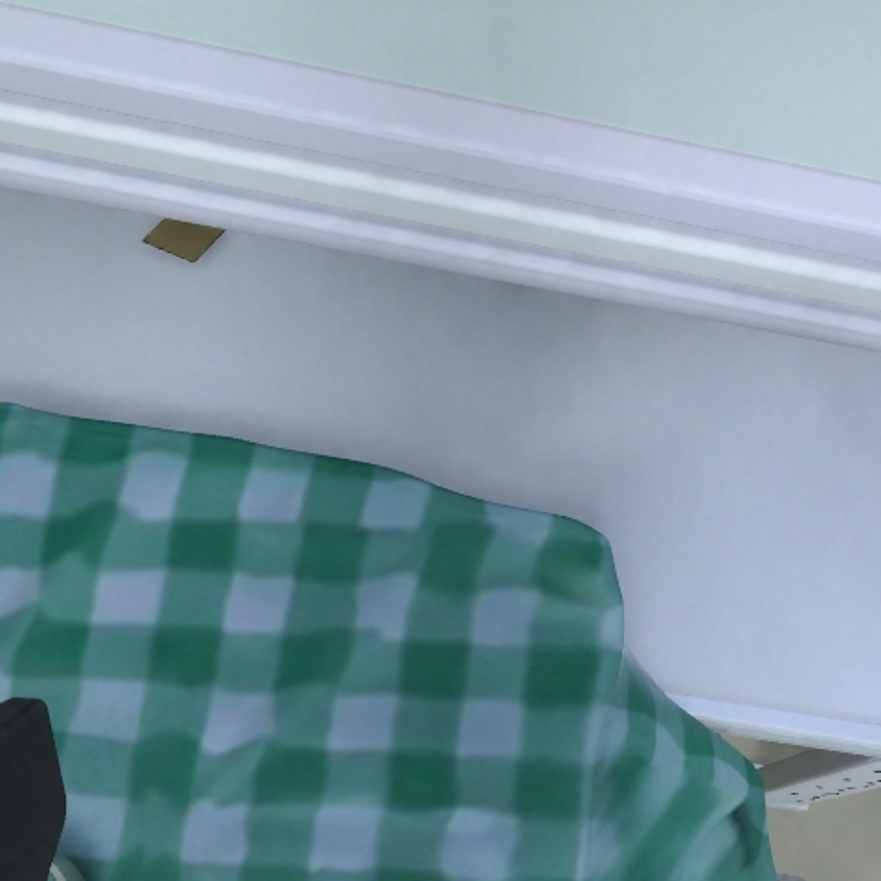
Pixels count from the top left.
Input: Tell me whether pixel column 814, row 74 is above or below the gripper axis in the wrist view, and how far. Report lengths in centimetres. Digits only. Count down as positive.
Output: -2.3
Input: Tell me whether pixel column 68, row 120 is above or below the gripper axis in the wrist view, and how far. Report lengths in centimetres. Digits only. Use signs: + is down.
Output: -1.8
Input: Tell me whether pixel column 96, row 107 is above or below the gripper axis in the wrist view, and how far. Report lengths in centimetres. Digits only. Count down as positive.
Output: -2.2
Input: What forward distance along the gripper's axis separates the fingertips from pixel column 96, row 107? Report lengths in centimetres. Digits only.
Output: 15.0
